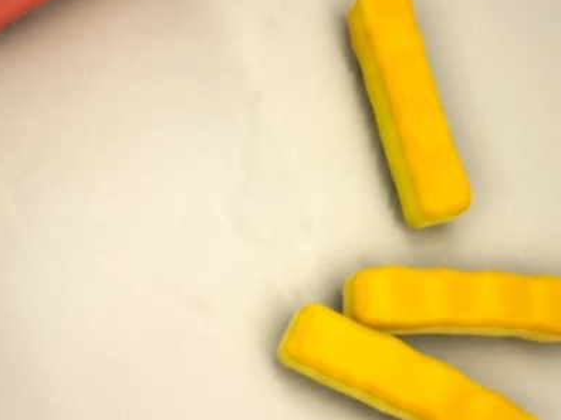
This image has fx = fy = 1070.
depth of the spot at 2,230
(Unit: metres) -> 0.214
distance camera the yellow fry at 405,90
(Unit: metres) -> 0.226
please estimate depth for the spot at 438,107
(Unit: metres) -> 0.227
Roughly how far is the spot at 540,193 from the yellow fry at 405,90 in the actual scene? (Unit: metres) -> 0.041
Depth to the spot at 212,324, please. (Unit: metres) -> 0.218
I want to know how far the spot at 540,193 is from the camera. (Unit: metres) -> 0.240
Tell me the distance between the spot at 212,324 and the spot at 91,253. (Unit: metres) -> 0.029
